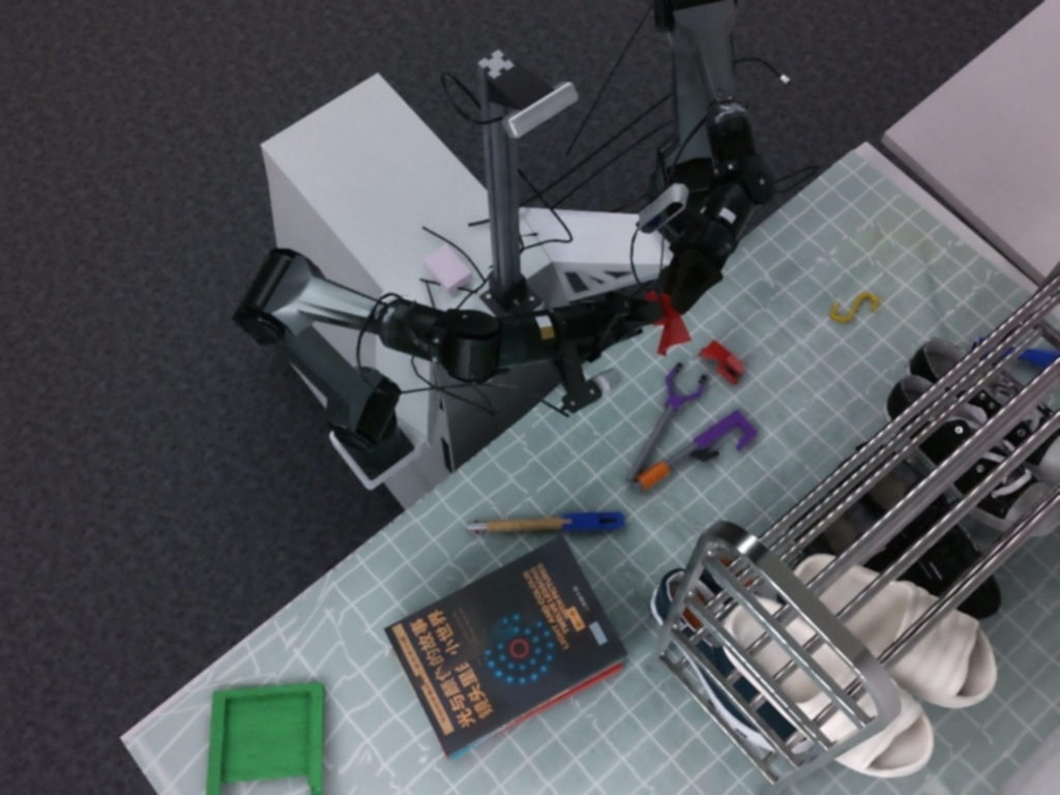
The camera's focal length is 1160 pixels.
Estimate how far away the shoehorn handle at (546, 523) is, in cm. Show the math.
Actual span: about 22.0 cm
Edges: (467, 527), (623, 520)
Apparent span = sqrt((623 - 467)^2 + (527 - 520)^2) = 156 px
Distance = focal length * actual span / apparent span = 1160 * 22.0 / 156 = 163.6 cm
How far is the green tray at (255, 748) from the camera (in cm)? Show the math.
Actual span: about 15.0 cm
Edges: (209, 738), (324, 738)
Apparent span = 324 - 209 = 115 px
Distance = focal length * actual span / apparent span = 1160 * 15.0 / 115 = 151.3 cm
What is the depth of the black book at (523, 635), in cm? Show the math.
Actual span: about 25.8 cm
Edges: (415, 693), (597, 597)
Apparent span = sqrt((597 - 415)^2 + (693 - 597)^2) = 206 px
Distance = focal length * actual span / apparent span = 1160 * 25.8 / 206 = 145.3 cm
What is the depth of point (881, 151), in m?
2.799
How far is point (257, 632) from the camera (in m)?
1.592
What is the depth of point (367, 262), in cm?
192.9
